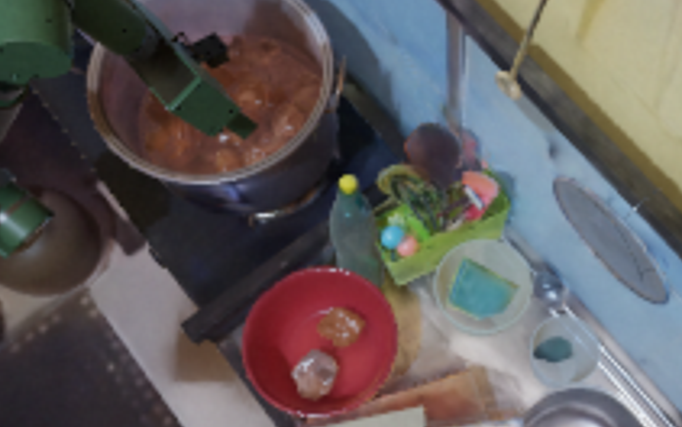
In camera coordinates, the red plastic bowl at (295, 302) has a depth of 95 centimetres.
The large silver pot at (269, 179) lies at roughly 90 centimetres from the camera.
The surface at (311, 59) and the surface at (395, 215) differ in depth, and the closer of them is the surface at (395, 215).
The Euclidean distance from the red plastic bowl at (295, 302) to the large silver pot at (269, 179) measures 17 centimetres.
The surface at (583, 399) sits 93 centimetres from the camera.
